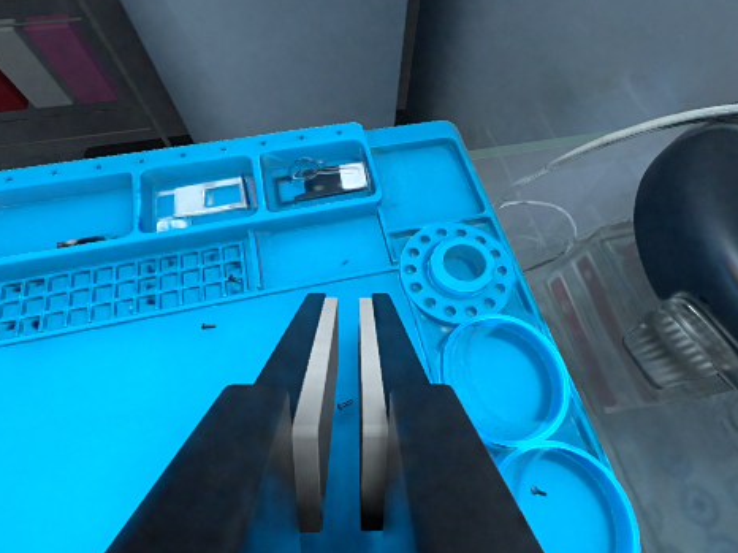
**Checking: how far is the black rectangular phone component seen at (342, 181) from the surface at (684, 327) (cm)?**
~12.8 centimetres

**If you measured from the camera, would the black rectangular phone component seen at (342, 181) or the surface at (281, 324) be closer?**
the surface at (281, 324)

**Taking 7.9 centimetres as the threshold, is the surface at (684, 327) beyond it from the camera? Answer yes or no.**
yes

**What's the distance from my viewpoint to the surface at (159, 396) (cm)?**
~10.1 centimetres

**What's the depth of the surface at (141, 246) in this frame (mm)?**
~121 millimetres

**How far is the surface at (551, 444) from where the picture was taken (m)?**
~0.092 metres

